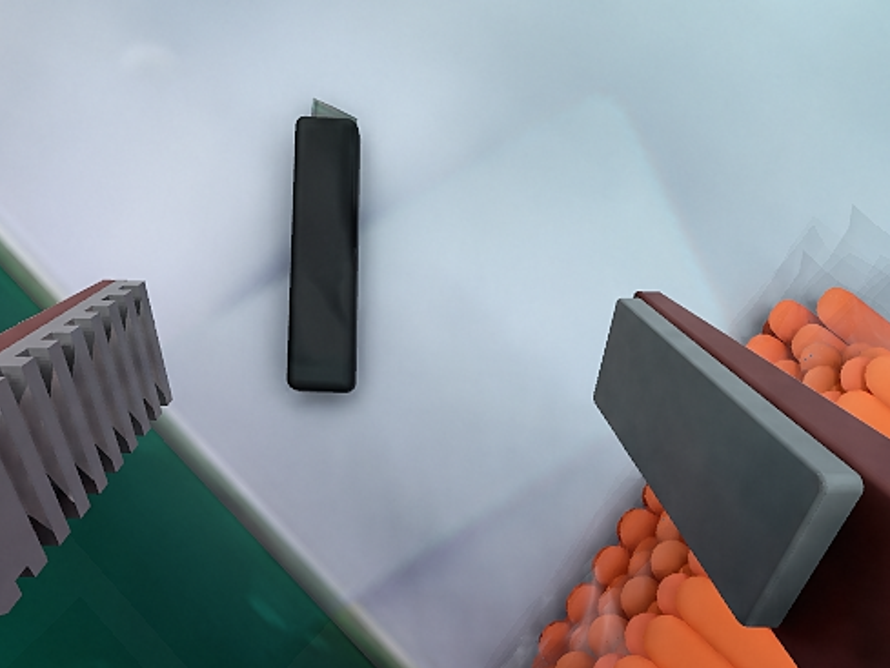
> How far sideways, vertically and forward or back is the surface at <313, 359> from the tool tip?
left 2.7 cm, down 4.3 cm, forward 7.9 cm
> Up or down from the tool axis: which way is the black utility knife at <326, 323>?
down
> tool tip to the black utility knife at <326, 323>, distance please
9.5 cm
